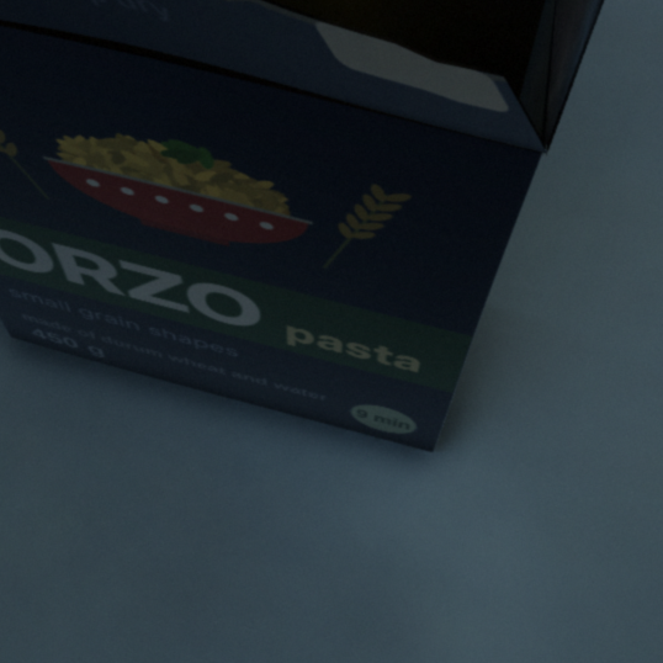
What distance separates pixel <166, 438> from the camera? Give it in millimeters. Return JSON.
=> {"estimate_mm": 263}
Checking: how far is pixel <561, 131> from my camera right now? Give it in millimeters. Return JSON.
=> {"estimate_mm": 301}
How far is it from pixel <601, 430> over to pixel <454, 647>? Give it in millimeters. Return JSON.
=> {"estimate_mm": 63}
Farther one, pixel <629, 5> or pixel <601, 430>? Return JSON.
=> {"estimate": "pixel <629, 5>"}
Camera-to-pixel <51, 406> range? Give it in millimeters. Return JSON.
=> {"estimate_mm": 266}
